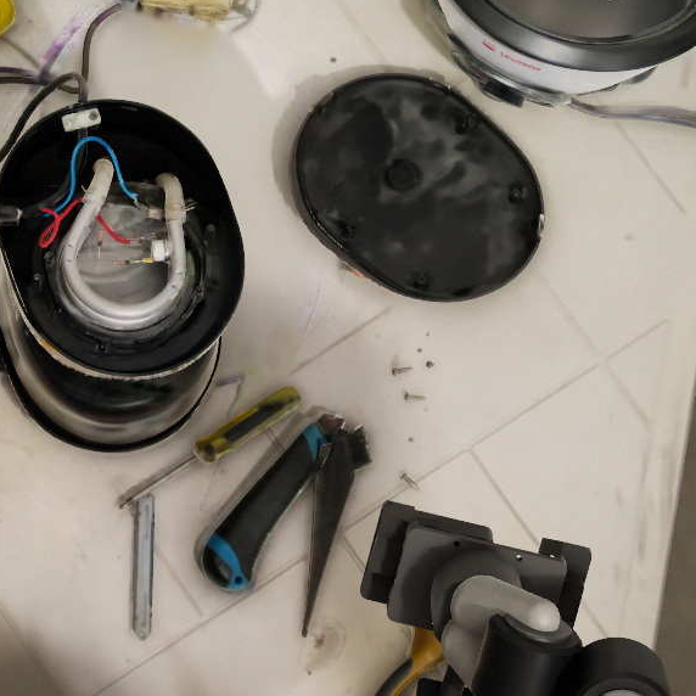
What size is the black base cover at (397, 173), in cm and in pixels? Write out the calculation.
Real span: about 20.0 cm
Edge pixels: (315, 103), (516, 276)
Span in the image = sqrt((516 - 315)^2 + (276 - 103)^2) = 265 px
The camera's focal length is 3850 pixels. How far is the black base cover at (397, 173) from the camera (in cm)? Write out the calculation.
Distance = focal length * real span / span in the image = 3850 * 20.0 / 265 = 290.6 cm
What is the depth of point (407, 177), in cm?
289.9
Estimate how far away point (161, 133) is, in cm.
271.3
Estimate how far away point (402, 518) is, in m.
2.424
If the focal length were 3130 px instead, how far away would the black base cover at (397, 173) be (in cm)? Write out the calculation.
Distance = focal length * real span / span in the image = 3130 * 20.0 / 265 = 236.2 cm
